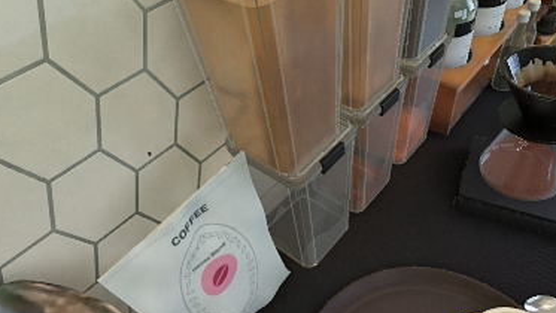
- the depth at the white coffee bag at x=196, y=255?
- About 36.4 cm.
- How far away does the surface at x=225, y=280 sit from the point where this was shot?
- About 40.2 cm.
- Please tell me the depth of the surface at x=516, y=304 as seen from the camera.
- About 41.3 cm.
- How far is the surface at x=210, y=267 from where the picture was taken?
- About 38.3 cm.
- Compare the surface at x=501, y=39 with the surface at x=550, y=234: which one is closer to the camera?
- The surface at x=550, y=234.
